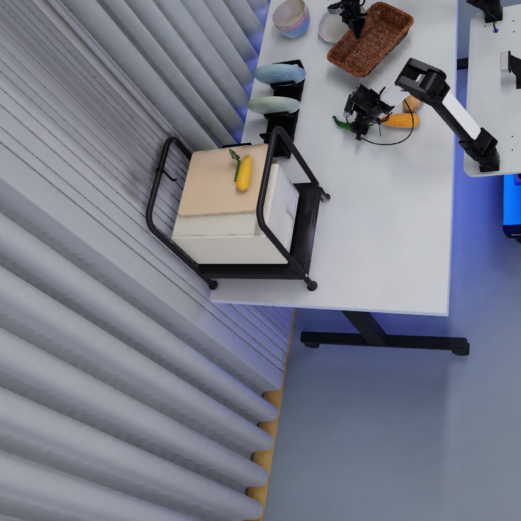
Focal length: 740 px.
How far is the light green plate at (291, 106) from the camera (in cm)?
268.1
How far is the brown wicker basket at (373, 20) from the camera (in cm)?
260.8
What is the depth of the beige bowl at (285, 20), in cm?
302.2
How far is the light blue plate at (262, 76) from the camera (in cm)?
270.4
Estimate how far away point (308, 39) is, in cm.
289.4
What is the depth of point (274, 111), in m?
2.67
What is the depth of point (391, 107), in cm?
229.7
